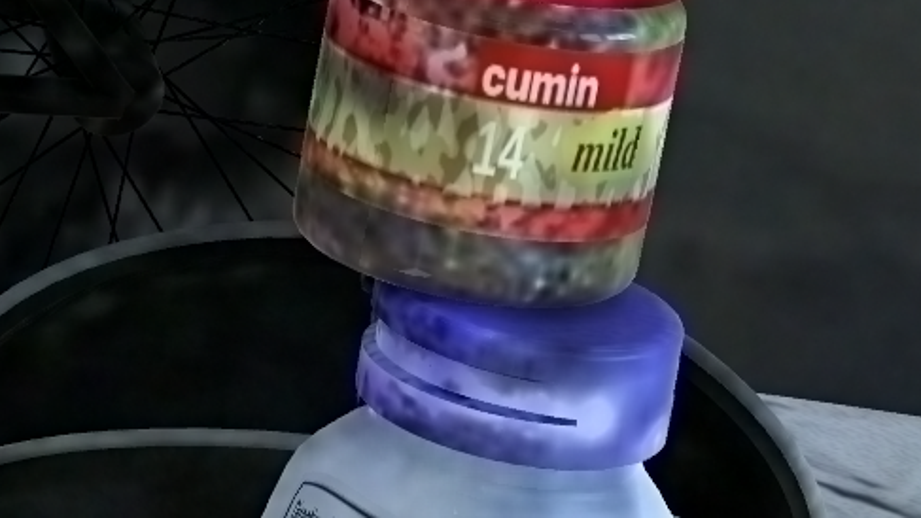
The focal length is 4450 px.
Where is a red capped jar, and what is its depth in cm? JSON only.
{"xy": [434, 103], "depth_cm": 54.9}
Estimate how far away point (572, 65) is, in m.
0.549
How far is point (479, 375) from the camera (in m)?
0.547
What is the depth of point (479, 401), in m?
0.548
